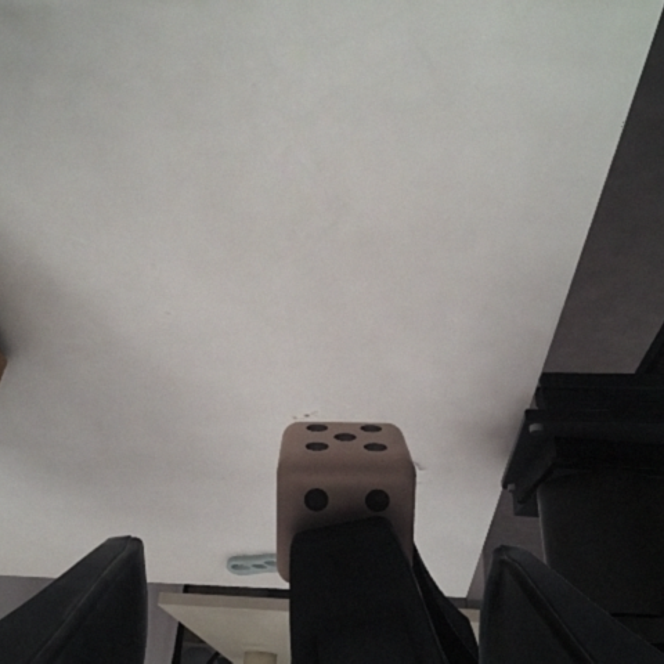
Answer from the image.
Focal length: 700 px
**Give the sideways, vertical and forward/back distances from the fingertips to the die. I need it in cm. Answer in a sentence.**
I can touch the die with my fingertips by moving 0.2 centimeters right, 0.8 centimeters up and 3.4 centimeters forward.

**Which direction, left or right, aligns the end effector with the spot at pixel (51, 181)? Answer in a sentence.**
To center on the spot at pixel (51, 181), the arm must translate left.

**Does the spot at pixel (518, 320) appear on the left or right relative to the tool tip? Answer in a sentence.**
Aligning the TCP with the spot at pixel (518, 320) requires a shift to the right.

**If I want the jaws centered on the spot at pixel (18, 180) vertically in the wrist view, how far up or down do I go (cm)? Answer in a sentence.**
In the tool frame, the up-or-down offset from the tool line to the spot at pixel (18, 180) is 6.0 centimeters up.

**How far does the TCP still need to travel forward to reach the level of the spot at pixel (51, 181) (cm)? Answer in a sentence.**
Looking down the gripper's axis, the fingertips are behind the spot at pixel (51, 181) by 19.8 centimeters.

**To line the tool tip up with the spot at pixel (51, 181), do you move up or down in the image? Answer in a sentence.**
In the camera picture, the vertical way to aim at the spot at pixel (51, 181) is up.

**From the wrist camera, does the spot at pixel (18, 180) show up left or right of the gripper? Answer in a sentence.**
In the photo, the spot at pixel (18, 180) is found to the left of the gripper.

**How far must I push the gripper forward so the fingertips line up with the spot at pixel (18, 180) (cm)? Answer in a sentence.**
Only counting the approach direction, the spot at pixel (18, 180) is forward of the fingertip plane by 19.9 centimeters.

